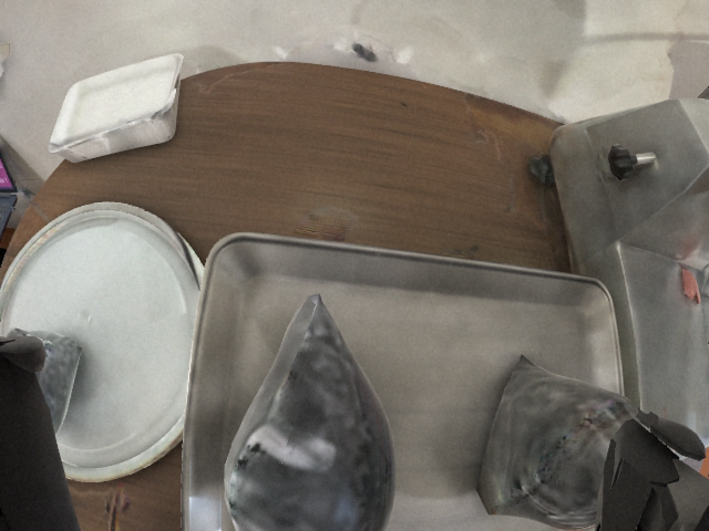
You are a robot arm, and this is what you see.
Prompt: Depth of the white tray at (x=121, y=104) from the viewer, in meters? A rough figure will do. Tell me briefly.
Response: That's 0.38 m.

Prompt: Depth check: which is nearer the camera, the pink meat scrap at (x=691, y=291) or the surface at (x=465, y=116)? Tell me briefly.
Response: The pink meat scrap at (x=691, y=291) sits closer.

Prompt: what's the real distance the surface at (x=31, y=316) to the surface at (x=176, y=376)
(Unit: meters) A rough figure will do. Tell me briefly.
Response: ~0.21 m

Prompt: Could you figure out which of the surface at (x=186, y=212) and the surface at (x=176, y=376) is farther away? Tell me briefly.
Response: The more distant is the surface at (x=186, y=212).

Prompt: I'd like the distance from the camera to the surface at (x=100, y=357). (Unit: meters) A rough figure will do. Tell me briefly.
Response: The depth is 0.29 m.

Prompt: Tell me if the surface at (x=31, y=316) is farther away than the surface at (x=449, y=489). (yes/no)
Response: Yes.

